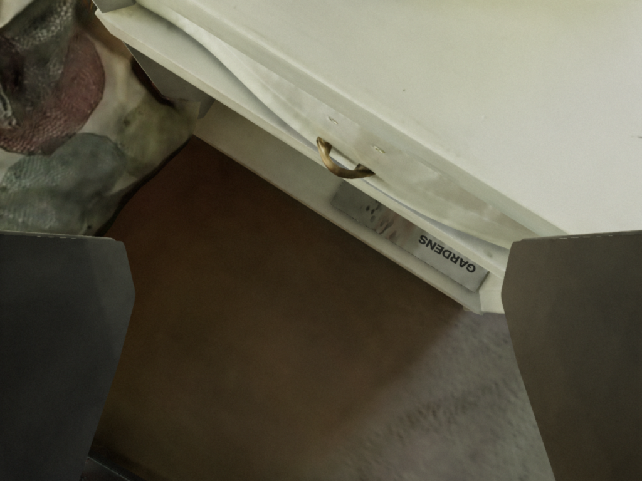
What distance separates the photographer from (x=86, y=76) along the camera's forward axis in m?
0.736

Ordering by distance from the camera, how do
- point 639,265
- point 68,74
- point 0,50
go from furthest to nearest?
point 68,74
point 0,50
point 639,265

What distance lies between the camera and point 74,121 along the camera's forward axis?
2.445 feet

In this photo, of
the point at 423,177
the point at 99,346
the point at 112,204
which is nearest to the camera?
the point at 99,346

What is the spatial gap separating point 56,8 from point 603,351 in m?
0.686

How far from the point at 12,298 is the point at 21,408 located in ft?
0.039

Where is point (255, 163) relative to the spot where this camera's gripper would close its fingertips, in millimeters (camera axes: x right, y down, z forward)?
(-81, -101, 834)

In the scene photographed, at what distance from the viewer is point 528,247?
0.103 meters

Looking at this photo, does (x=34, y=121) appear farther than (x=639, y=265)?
Yes

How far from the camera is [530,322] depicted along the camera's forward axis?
103mm

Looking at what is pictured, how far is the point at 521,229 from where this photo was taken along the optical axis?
0.484 metres

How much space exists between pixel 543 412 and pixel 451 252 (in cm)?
84.8

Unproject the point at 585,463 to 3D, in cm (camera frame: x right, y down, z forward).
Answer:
(3.0, 2.5, 8.5)

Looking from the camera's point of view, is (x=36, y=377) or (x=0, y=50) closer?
(x=36, y=377)

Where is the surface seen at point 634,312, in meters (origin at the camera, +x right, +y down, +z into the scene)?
(0.030, 0.007, 0.072)

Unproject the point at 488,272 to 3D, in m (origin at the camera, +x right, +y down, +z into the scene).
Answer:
(0.206, 0.039, 0.939)

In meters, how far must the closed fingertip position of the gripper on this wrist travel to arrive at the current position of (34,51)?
0.640

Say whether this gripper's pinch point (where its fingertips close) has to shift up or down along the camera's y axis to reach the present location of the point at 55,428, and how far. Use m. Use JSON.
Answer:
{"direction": "down", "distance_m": 0.018}

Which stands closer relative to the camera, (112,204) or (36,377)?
(36,377)

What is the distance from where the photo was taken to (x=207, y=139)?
3.124ft

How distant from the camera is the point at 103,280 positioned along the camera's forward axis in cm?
10.2

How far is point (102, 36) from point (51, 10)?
0.080 metres

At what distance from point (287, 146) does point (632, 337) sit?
0.891m

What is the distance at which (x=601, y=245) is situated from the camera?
0.079 meters

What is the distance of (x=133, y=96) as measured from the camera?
788 mm

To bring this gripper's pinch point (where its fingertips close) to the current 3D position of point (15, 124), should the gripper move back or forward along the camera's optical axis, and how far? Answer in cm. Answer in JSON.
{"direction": "forward", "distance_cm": 56.5}
